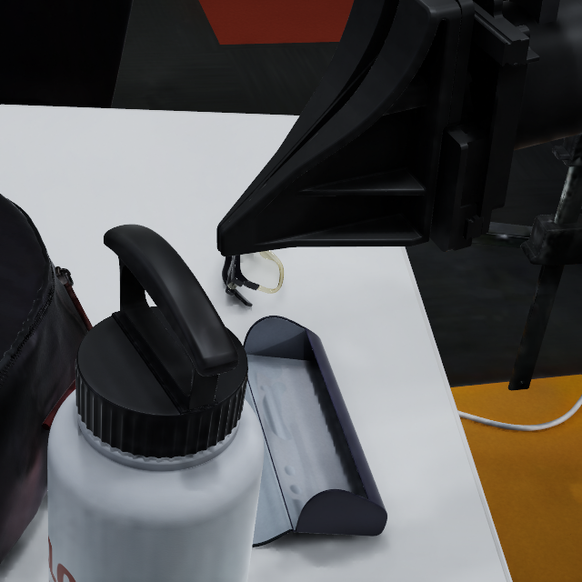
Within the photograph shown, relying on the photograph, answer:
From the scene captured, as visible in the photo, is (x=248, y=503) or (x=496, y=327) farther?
(x=496, y=327)

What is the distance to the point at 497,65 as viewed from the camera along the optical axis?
471 millimetres

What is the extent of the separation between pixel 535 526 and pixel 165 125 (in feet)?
3.071

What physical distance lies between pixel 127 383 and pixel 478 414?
5.074 feet

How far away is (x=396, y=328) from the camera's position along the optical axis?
953 mm

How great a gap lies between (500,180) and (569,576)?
1368 mm

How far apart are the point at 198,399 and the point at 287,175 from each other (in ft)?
0.301

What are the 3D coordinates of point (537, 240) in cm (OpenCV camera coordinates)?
(19.2, -3.9, 102.0)

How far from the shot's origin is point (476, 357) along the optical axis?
2123mm

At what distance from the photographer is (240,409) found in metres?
0.530

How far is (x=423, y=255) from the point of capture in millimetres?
2348

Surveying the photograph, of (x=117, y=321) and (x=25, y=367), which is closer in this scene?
(x=117, y=321)

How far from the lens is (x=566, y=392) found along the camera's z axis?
6.801 feet

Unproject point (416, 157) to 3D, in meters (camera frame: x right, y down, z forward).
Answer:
(0.047, -0.050, 0.492)

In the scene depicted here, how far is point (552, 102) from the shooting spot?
487 mm

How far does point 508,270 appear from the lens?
7.674 feet

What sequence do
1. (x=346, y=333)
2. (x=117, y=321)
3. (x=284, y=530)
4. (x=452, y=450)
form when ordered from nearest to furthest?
(x=117, y=321) → (x=284, y=530) → (x=452, y=450) → (x=346, y=333)
